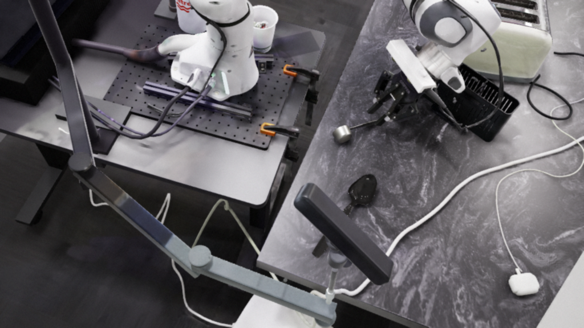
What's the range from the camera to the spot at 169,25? 1.5 m
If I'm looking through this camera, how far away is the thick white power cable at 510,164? 1.3 m
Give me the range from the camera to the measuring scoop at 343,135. 1.2 m
